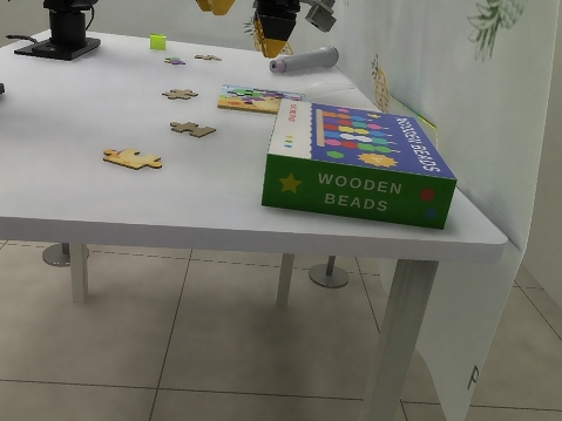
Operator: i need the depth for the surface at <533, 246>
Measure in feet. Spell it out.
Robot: seven feet
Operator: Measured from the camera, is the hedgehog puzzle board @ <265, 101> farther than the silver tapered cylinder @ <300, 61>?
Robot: no
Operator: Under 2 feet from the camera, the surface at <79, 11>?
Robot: no
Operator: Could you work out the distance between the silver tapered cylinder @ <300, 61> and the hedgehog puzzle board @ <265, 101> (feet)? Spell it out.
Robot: one foot
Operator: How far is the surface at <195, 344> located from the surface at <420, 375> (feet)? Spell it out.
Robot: two feet
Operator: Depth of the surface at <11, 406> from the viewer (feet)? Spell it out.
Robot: four feet
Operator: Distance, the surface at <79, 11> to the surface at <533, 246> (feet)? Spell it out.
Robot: six feet
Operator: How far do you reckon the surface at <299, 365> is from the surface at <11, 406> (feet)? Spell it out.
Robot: two feet
